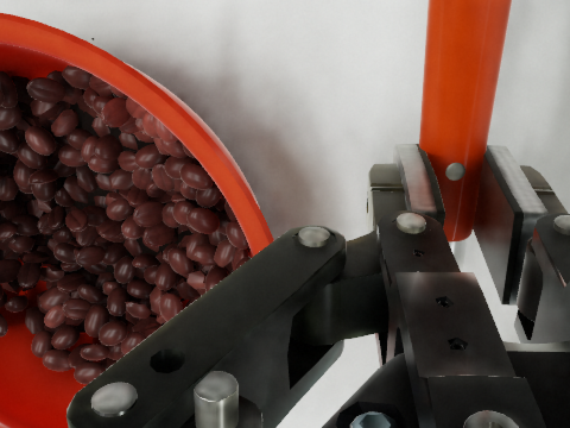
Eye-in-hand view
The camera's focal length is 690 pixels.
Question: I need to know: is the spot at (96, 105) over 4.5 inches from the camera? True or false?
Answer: True.

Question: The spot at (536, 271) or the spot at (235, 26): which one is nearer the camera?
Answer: spot at (536, 271)

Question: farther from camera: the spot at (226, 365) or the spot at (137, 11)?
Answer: spot at (137, 11)

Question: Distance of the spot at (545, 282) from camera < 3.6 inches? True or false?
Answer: False.

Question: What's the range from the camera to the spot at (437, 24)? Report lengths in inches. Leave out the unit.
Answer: 6

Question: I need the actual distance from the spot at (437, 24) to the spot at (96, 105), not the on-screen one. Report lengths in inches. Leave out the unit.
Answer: 5

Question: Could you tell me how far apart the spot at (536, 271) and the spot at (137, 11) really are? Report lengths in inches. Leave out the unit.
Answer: 6

